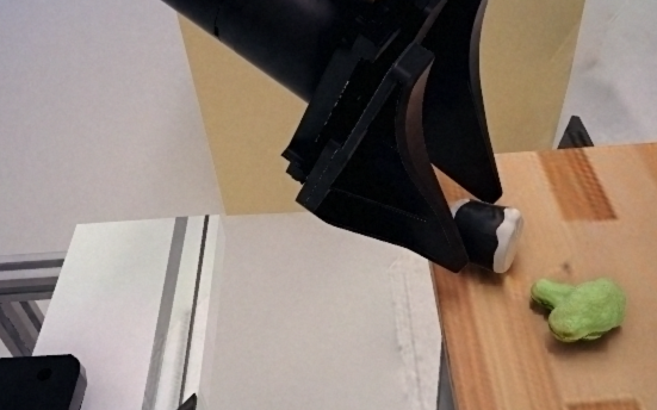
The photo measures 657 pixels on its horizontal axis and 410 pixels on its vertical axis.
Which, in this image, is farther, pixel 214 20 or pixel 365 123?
pixel 214 20

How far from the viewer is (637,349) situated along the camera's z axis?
0.976 feet

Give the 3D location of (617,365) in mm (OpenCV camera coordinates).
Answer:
(130, 72, 293)

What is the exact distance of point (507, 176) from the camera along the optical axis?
0.389 m

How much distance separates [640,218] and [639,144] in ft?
0.220

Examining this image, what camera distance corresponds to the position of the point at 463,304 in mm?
323

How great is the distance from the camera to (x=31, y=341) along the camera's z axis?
1.342 feet

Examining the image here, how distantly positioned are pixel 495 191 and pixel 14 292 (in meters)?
0.276

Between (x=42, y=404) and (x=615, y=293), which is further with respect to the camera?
(x=615, y=293)

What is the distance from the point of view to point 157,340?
307 mm

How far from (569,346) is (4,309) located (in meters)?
0.312

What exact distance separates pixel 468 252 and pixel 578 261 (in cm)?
6.2

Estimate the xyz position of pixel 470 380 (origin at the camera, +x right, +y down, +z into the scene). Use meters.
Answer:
(0.063, 0.078, 0.292)

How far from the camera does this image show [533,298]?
1.030 feet

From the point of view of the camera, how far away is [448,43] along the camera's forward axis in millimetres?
305

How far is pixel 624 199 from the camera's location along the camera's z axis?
0.368 m

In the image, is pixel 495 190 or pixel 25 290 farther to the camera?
pixel 25 290
